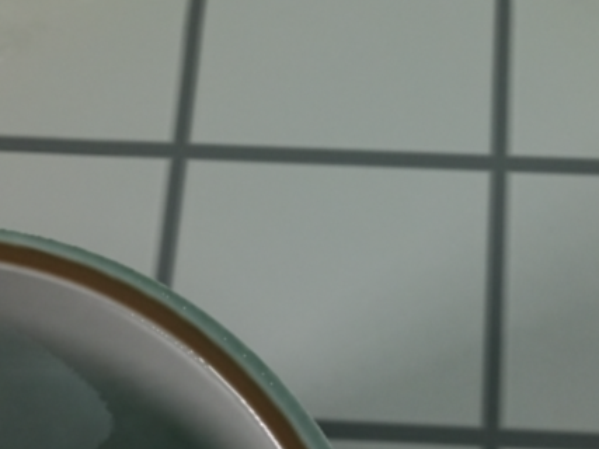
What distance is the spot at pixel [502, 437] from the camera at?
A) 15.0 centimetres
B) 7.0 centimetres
A) 15.0 centimetres

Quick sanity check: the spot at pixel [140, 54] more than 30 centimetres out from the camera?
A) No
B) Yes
A) No

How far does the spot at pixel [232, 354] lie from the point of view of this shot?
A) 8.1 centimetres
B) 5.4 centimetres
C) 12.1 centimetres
A) 8.1 centimetres

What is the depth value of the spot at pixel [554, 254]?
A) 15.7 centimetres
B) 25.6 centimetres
A) 15.7 centimetres

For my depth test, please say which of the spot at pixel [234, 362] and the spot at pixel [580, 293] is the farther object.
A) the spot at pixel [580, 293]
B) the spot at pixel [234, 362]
A) the spot at pixel [580, 293]

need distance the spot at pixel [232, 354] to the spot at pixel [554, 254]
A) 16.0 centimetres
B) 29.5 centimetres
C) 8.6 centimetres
C) 8.6 centimetres

